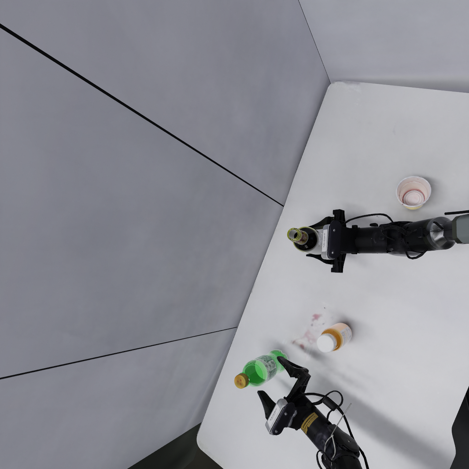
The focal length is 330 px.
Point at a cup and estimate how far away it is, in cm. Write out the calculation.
Location: (409, 197)
Opposite edges: (413, 176), (413, 207)
Size in pixels = 207 - 176 = 31 px
Physical size ≈ 7.2 cm
Distance = focal length * physical size / size in pixels = 330 * 7.2 / 31 = 76.6 cm
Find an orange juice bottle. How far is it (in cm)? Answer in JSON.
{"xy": [340, 335], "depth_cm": 75.9}
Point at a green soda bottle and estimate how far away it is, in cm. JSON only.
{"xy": [268, 364], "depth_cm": 82.2}
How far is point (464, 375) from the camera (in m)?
0.747
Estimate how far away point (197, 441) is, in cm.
104.5
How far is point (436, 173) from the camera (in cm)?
82.5
